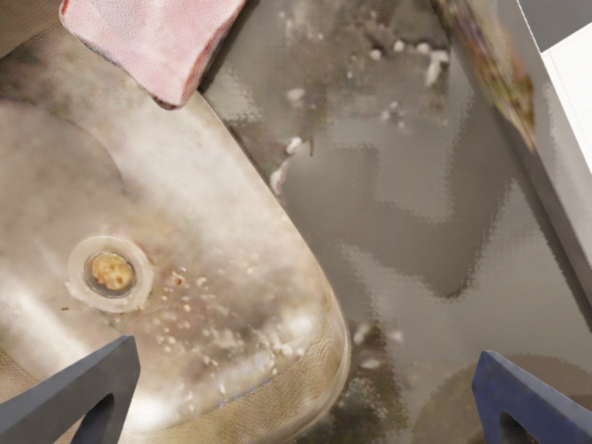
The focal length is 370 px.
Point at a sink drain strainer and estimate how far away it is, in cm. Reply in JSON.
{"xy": [116, 267], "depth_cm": 37.3}
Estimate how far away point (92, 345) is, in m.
0.389
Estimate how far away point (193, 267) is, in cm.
36.1
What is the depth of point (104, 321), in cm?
38.1
